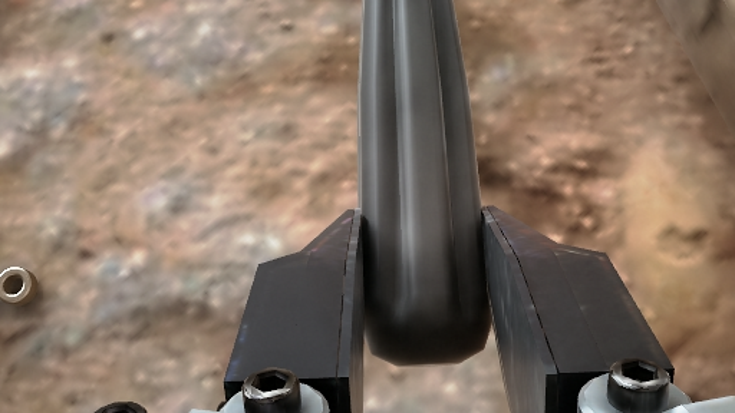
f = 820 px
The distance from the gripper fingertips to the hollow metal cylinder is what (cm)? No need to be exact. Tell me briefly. 11 cm away.
